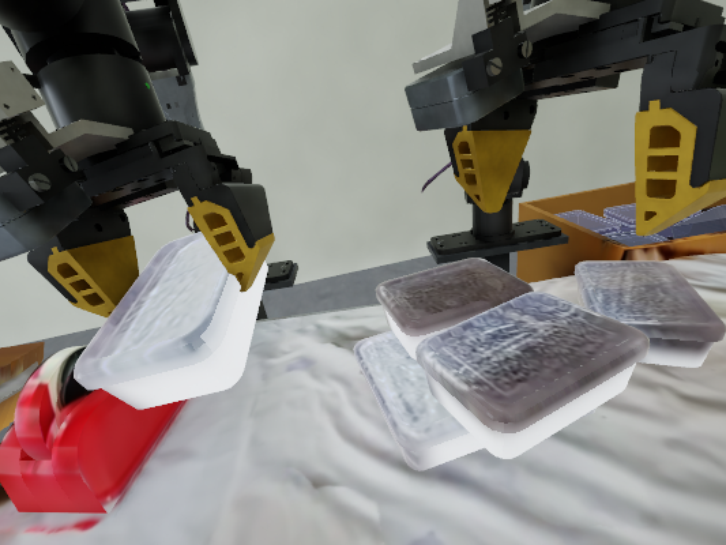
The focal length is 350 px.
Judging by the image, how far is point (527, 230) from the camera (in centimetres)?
61.1

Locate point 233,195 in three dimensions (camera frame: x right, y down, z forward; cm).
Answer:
(-6.8, -4.0, 17.5)

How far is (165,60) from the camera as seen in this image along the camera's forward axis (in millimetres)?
394

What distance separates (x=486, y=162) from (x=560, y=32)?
0.084m

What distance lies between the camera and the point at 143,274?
0.762ft

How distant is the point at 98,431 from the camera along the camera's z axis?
275mm

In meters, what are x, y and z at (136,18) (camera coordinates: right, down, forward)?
(-0.253, -0.283, 0.366)

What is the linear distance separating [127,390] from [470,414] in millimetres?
205

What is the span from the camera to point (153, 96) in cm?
19.2

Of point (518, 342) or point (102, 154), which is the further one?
point (518, 342)

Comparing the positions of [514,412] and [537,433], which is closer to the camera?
[514,412]

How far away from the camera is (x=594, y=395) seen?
241mm

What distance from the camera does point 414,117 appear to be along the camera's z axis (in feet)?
0.611

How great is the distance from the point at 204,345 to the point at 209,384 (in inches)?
1.33

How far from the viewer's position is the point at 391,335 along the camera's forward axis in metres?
0.364

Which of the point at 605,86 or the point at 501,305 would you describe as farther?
the point at 501,305

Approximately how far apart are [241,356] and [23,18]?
0.602 ft
